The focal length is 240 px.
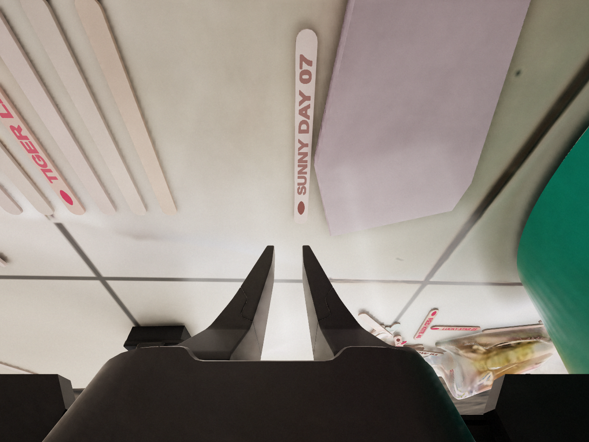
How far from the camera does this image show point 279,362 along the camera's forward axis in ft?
0.092

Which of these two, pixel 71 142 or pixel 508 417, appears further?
pixel 71 142

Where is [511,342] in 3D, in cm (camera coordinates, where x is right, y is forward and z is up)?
(28.5, 31.3, -15.9)

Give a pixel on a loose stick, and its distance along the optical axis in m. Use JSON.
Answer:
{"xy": [302, 136], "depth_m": 0.134}

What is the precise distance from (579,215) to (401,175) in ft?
0.356

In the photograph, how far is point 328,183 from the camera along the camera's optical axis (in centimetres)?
14.4

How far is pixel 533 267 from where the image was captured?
0.610ft

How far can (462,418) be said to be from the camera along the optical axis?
80 mm

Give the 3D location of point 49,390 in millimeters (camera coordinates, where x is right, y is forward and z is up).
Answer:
(-65, 63, -45)

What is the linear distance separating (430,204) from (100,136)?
0.200 meters

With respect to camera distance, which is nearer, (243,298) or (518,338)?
(243,298)

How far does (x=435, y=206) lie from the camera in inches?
6.29

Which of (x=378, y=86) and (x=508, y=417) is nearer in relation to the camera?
(x=508, y=417)

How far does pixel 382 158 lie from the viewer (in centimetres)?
13.5

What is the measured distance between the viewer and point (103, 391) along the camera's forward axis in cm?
2.5

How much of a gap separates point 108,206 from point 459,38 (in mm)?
213

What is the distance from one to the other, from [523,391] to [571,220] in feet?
0.473

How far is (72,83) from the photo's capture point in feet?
0.370
